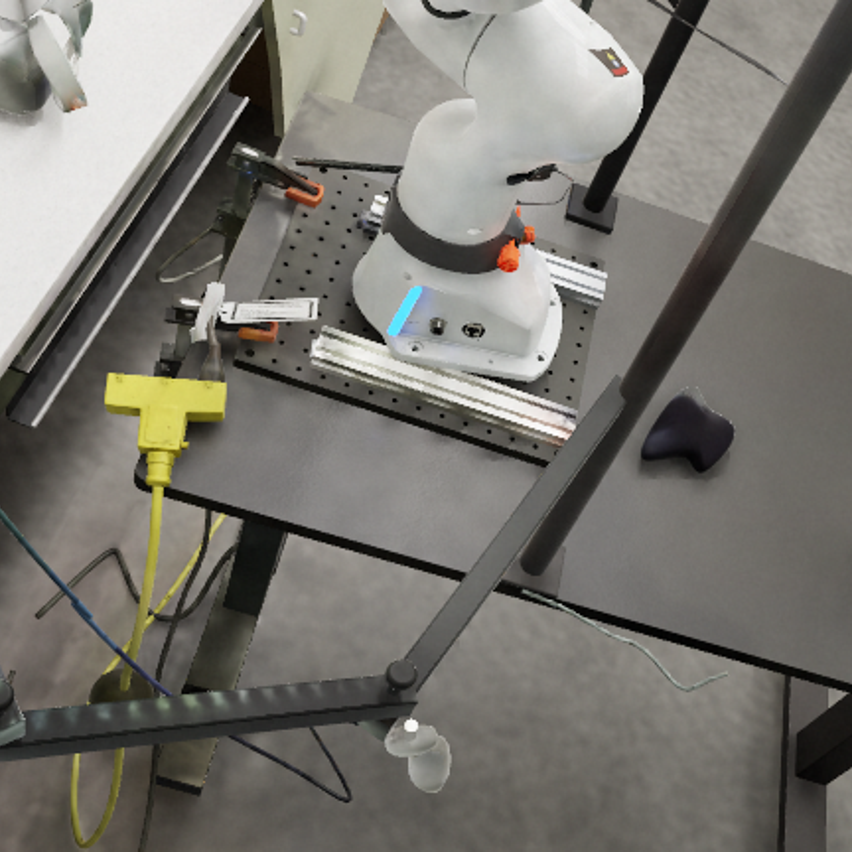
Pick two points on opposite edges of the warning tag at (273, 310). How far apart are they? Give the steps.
Actual size ≈ 9.3 cm
Edge pixels: (219, 314), (317, 308)
Apparent size = √((317 - 219)² + (314 - 308)²) = 98 px
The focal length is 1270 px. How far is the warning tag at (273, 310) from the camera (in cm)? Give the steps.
Depth = focal length · actual size / apparent size = 1270 · 9.3 / 98 = 120.5 cm
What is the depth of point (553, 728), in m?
2.016
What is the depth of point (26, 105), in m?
1.236
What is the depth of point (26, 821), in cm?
171.0
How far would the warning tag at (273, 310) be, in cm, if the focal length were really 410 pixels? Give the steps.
Depth = focal length · actual size / apparent size = 410 · 9.3 / 98 = 38.9 cm
